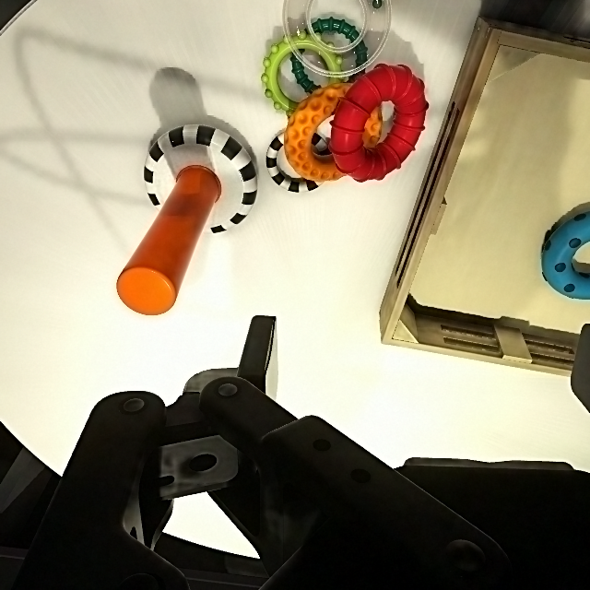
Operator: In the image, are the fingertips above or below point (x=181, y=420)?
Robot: above
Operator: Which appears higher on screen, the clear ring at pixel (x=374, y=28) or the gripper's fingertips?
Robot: the clear ring at pixel (x=374, y=28)
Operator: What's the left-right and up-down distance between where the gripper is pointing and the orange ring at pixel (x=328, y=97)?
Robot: left 1 inch and up 2 inches
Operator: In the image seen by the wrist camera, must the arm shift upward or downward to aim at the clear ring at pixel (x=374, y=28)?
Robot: up
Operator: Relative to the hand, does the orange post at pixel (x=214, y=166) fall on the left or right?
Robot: left
